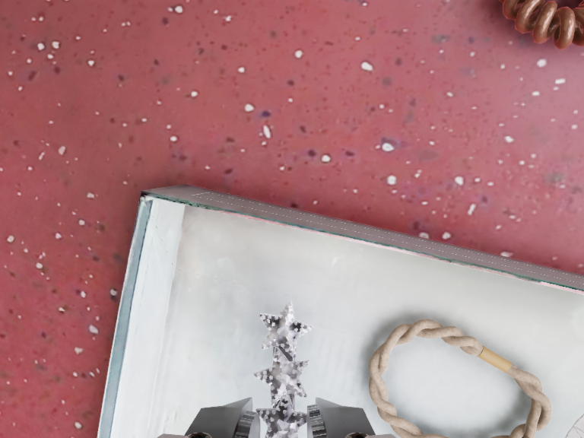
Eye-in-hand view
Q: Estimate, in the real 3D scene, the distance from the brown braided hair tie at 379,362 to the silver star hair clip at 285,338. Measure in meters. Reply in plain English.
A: Between the brown braided hair tie at 379,362 and the silver star hair clip at 285,338, the distance is 0.043 meters.
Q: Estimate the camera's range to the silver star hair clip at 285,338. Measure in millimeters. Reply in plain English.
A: Along the camera's viewing axis, the silver star hair clip at 285,338 is 152 millimeters out.
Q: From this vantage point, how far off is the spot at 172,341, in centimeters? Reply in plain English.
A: From the viewpoint of this photo, the spot at 172,341 is 19.4 centimeters away.
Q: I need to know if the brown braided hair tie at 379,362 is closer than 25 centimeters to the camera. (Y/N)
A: Y.
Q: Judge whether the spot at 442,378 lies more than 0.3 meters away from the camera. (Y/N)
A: N.
